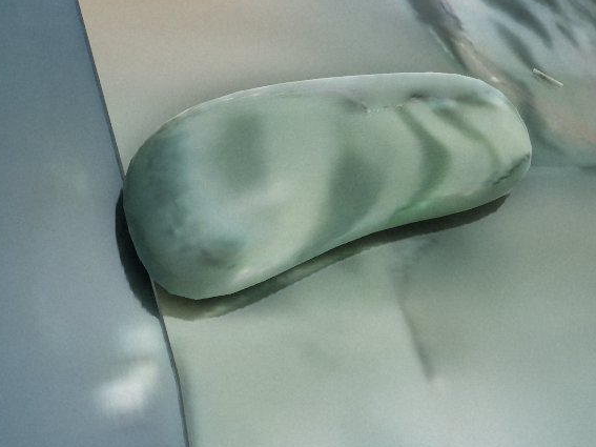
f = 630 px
- What's the camera depth reading for the spot at [283, 148]? Round it. Say it as you would aloud.
- Thirteen centimetres
- Determine whether the spot at [186, 126] is positioned at a distance of less than 20 centimetres from the camera. Return a boolean.
- True
- Compute the depth of the spot at [360, 90] in camera coordinates. Round it. Say it as you would aloud.
- Fifteen centimetres
- Could you work out the distance between the spot at [186, 126] and the spot at [283, 148]? Round it. Say it as you would aloud.
- Two centimetres
- Pick the nearer of the spot at [274, 215] and the spot at [404, 144].
- The spot at [274, 215]
- Between the spot at [449, 88] and the spot at [362, 112], which is nearer the lens?
- The spot at [362, 112]
